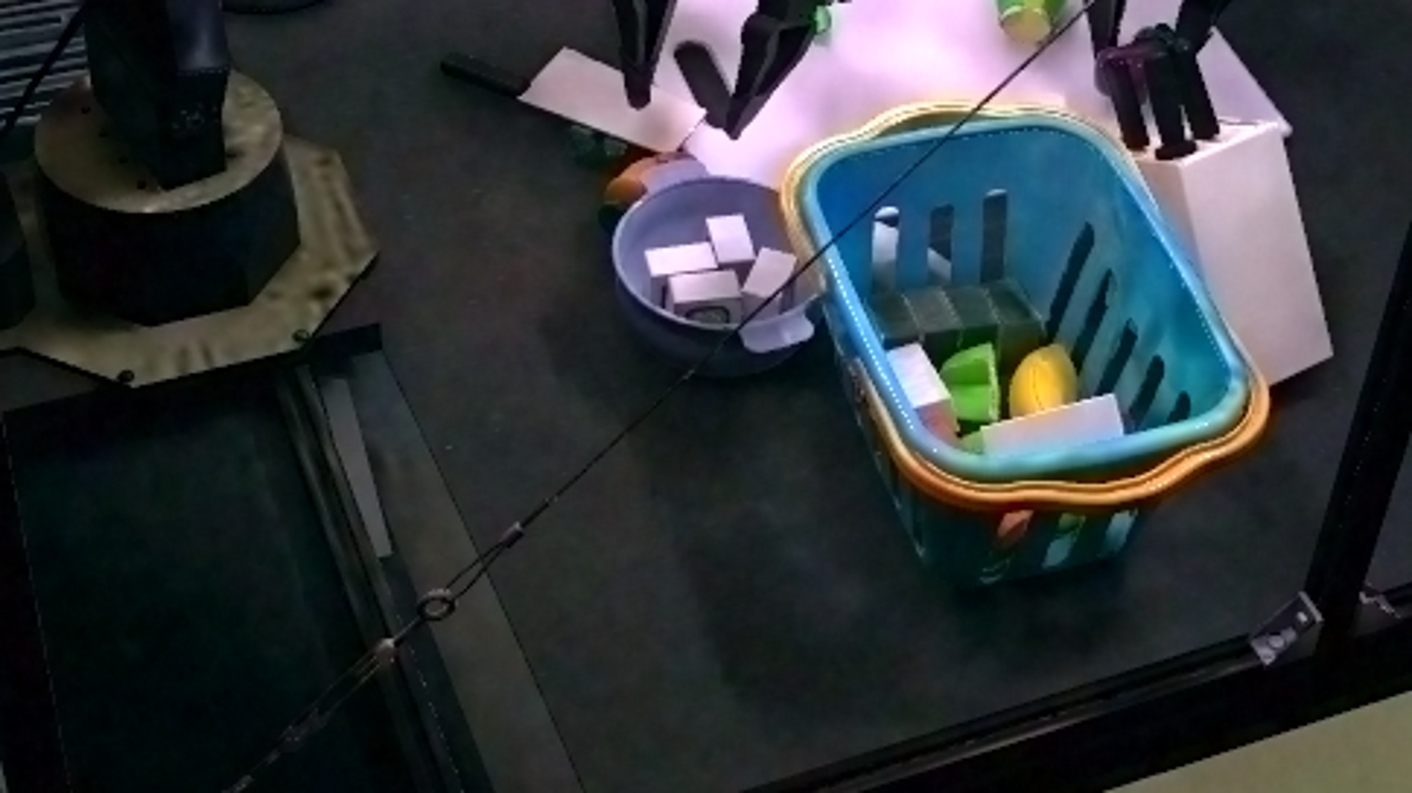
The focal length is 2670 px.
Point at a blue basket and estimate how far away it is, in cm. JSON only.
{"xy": [1072, 158], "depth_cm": 142.8}
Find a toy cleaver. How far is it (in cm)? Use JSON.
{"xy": [567, 77], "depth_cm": 160.6}
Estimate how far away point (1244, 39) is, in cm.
170.7
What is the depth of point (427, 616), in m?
1.048
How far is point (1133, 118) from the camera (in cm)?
143.5
